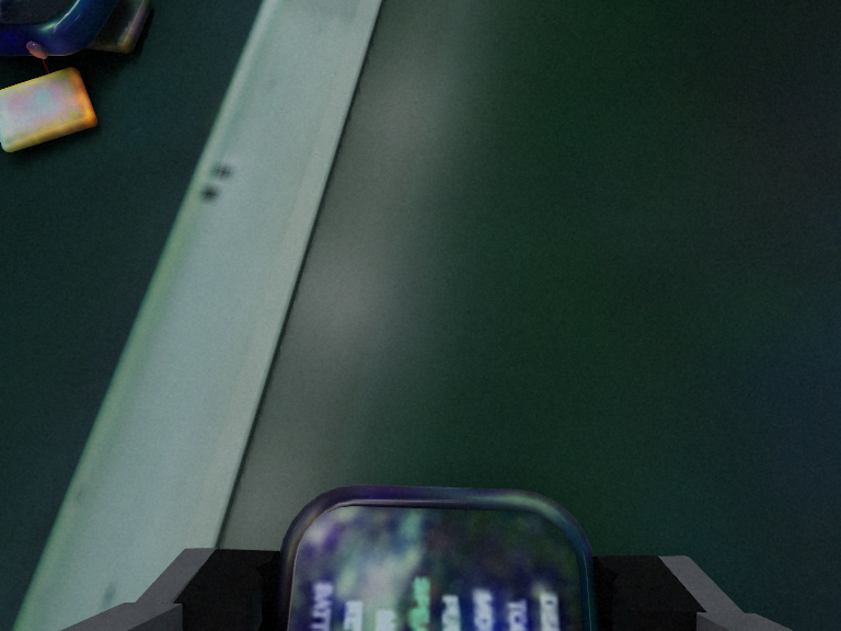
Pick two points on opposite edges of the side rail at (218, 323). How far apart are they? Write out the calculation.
Physical size ≈ 4.6 cm
Endpoints: (143, 294), (280, 348)
Size in the image = √((280 − 143)² + (348 − 294)²) = 147 px
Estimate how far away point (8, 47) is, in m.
0.181
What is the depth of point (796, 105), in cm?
18.6
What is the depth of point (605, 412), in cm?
15.3
